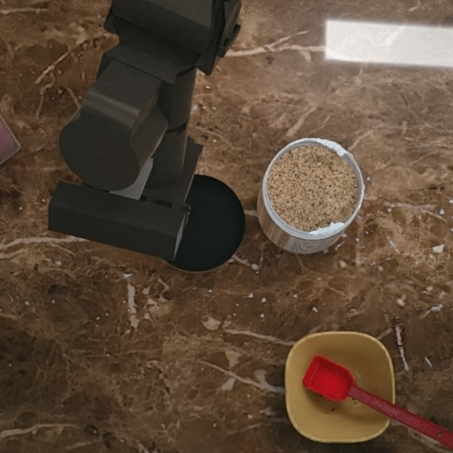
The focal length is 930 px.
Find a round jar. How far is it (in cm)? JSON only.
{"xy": [324, 182], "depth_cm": 80.4}
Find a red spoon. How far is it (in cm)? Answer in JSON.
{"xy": [342, 381], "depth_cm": 82.0}
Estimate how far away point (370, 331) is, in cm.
84.8
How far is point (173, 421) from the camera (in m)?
0.827
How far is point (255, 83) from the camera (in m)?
0.893
